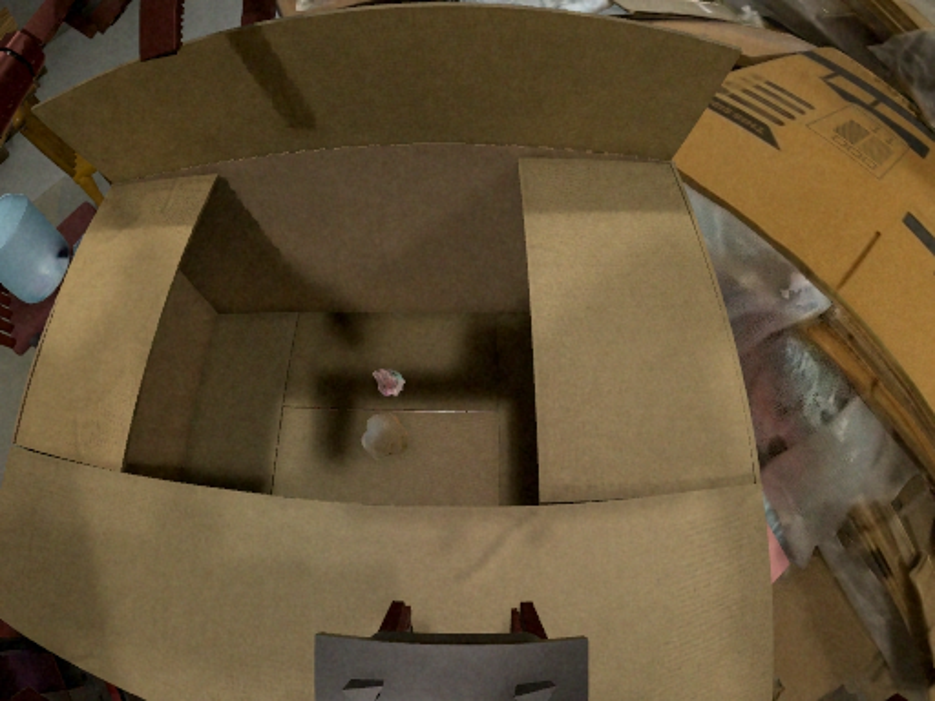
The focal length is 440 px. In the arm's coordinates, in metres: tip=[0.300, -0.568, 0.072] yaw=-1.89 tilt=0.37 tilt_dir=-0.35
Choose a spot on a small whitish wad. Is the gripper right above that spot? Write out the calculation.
Small whitish wad: pixel (384, 442)
Where the gripper would land: (462, 607)
Error right in the picture: about -0.077 m
Error up in the picture: about 0.127 m
Picture right, in the arm's axes = (cos(yaw), sin(yaw)) = (cos(-1.89), sin(-1.89)) = (-0.314, -0.949)
Picture up, in the arm's axes = (-sin(yaw), cos(yaw)) = (0.949, -0.314)
Move = error right * picture right + error up * picture up = -0.077 * (-0.314, -0.949) + 0.127 * (0.949, -0.314) = (0.145, 0.033) m
Target = tip + move = (0.300, -0.568) + (0.145, 0.033) = (0.445, -0.535) m
Length of the move = sqrt(0.145^2 + 0.033^2) = 0.149 m
Lined up (within 0.02 m)? 0.149 >= 0.02, so no
